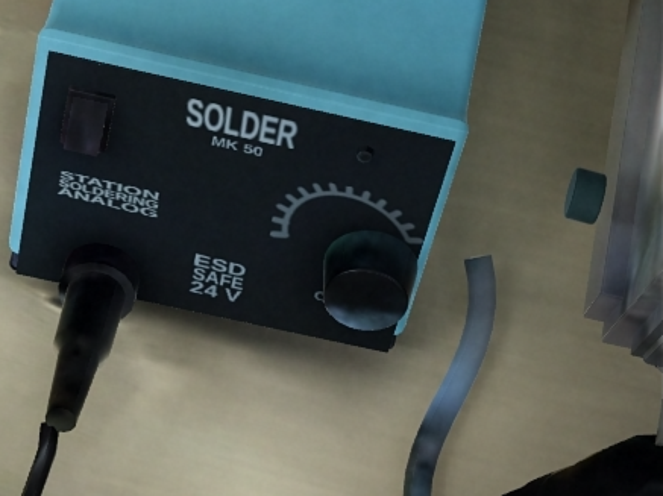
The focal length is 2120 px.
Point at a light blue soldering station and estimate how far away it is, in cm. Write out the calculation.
Pixel: (219, 96)
Opposite edges: (33, 74), (463, 146)
Size in pixels = √((463 - 33)² + (146 - 74)²) = 436 px
Actual size ≈ 11.0 cm
Distance from the camera = focal length × actual size / size in pixels = 2120 × 11.0 / 436 = 53.5 cm
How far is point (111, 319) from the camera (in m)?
0.555
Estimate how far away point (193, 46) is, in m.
0.541
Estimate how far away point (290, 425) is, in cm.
59.6
